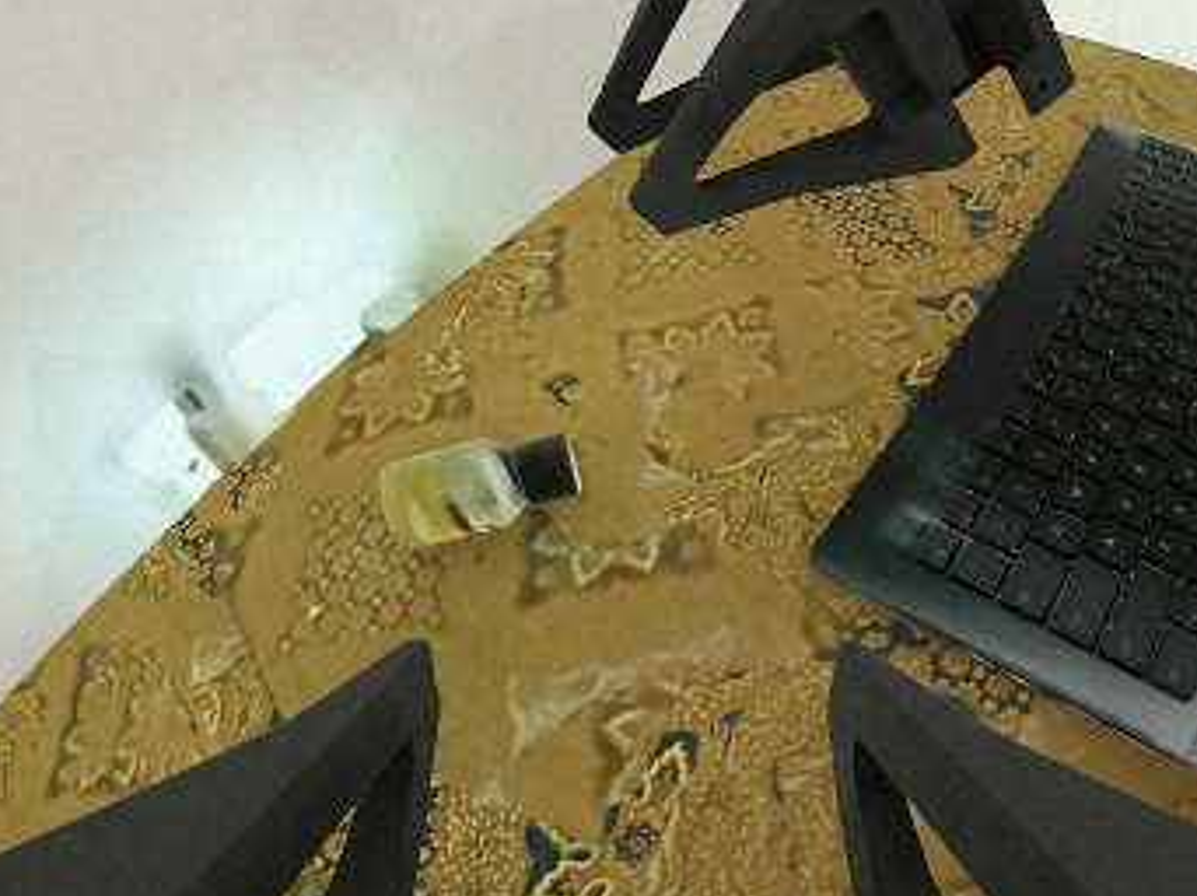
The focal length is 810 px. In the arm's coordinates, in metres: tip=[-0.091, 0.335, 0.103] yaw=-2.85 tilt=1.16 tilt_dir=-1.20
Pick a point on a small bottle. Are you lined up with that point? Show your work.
Small bottle: at (456, 509)
Spot straight below the gripper: (711, 851)
Gap right in the image ≈ -0.079 m
Gap up in the image ≈ 0.112 m
Image right, in the arm's axes = (cos(yaw), sin(yaw)) = (cos(-2.85), sin(-2.85)) = (-0.958, -0.287)
Image up, in the arm's axes = (-sin(yaw), cos(yaw)) = (0.287, -0.958)
Move = gap right × image right + gap up × image up = -0.079 × (-0.958, -0.287) + 0.112 × (0.287, -0.958) = (0.108, -0.085) m
Goal = tip + move = (-0.091, 0.335) + (0.108, -0.085) = (0.017, 0.250) m
Length of the move = √(0.108² + (-0.085)²) = 0.137 m
Lined up (within 0.02 m)? 0.137 ≥ 0.02, so no
